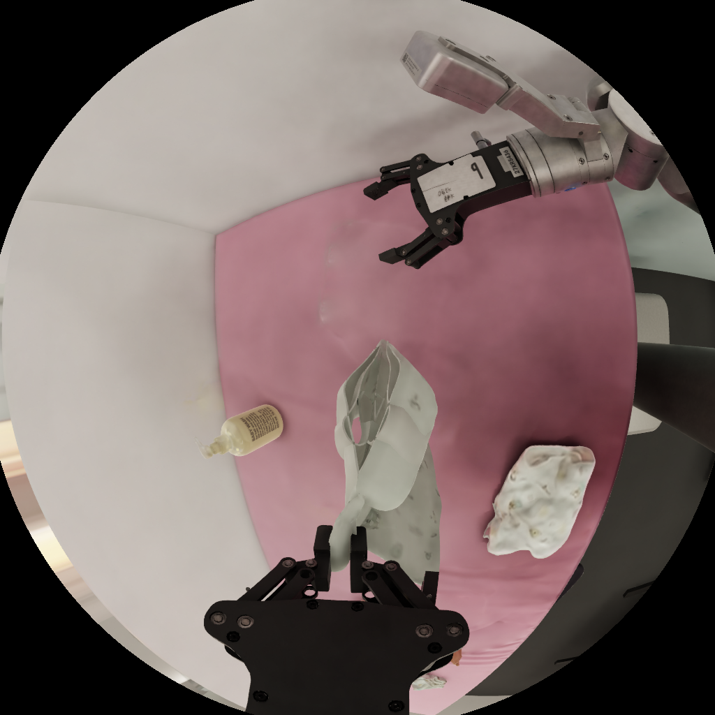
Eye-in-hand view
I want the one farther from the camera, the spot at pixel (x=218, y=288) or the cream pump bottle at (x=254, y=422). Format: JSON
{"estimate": "spot at pixel (x=218, y=288)"}

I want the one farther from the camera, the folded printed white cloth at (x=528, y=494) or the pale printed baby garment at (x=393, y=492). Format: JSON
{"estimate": "folded printed white cloth"}

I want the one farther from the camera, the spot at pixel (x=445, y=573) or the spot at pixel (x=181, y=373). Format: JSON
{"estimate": "spot at pixel (x=181, y=373)"}

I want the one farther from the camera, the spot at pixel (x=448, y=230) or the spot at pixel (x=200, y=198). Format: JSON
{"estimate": "spot at pixel (x=200, y=198)"}

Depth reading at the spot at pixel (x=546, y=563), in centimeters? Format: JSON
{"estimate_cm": 27.4}

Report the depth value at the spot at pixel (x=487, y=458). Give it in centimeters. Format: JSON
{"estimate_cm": 32.3}

